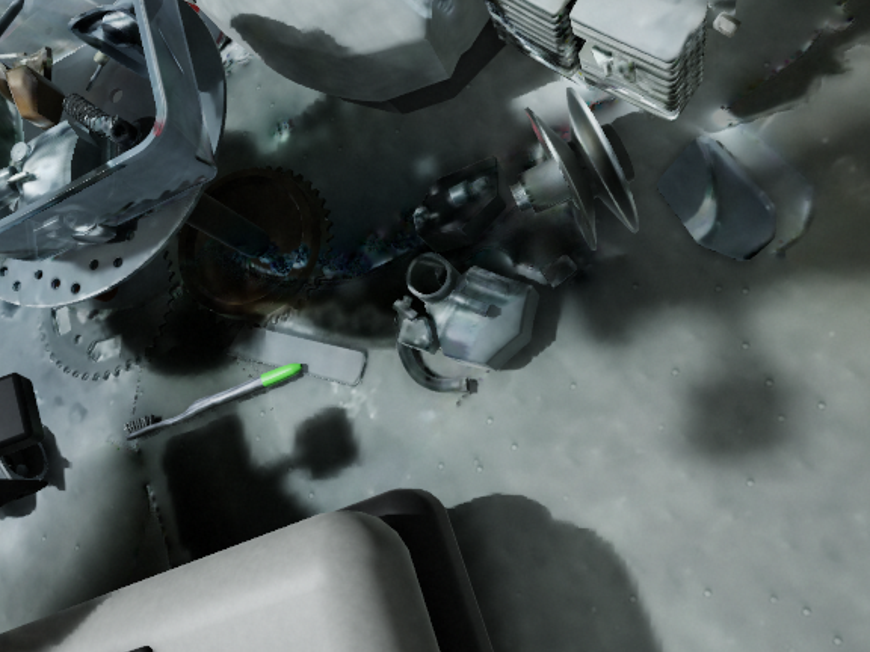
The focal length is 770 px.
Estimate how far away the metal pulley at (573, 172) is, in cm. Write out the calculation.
Actual span ≈ 8.1 cm
Opposite edges: (516, 200), (625, 148)
Apparent span = √((625 - 516)² + (200 - 148)²) = 121 px
Distance = focal length × actual span / apparent span = 770 × 8.1 / 121 = 51.5 cm
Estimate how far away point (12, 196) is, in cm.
41.8
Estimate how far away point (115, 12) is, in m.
0.424
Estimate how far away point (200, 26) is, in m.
0.472
